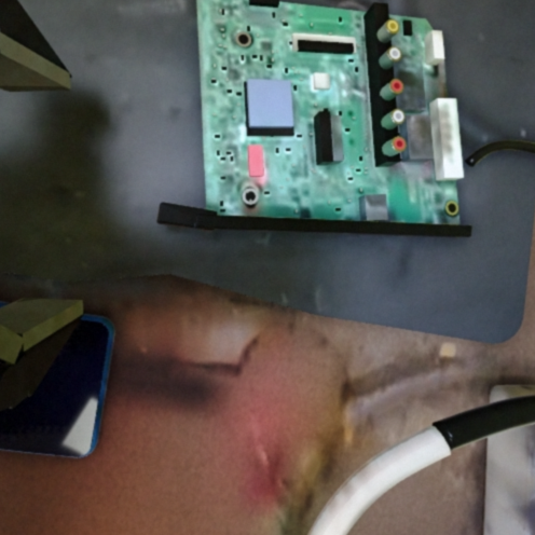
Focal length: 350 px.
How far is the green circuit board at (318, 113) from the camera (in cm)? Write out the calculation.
True span ~ 14.6 cm
Edge pixels: (201, 110), (458, 117)
Span in the image = sqrt((458 - 201)**2 + (117 - 110)**2) = 257 px
Depth = focal length * true span / span in the image = 350 * 14.6 / 257 = 19.9 cm
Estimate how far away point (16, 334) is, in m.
0.110
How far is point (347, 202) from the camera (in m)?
0.193
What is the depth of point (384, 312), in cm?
21.2
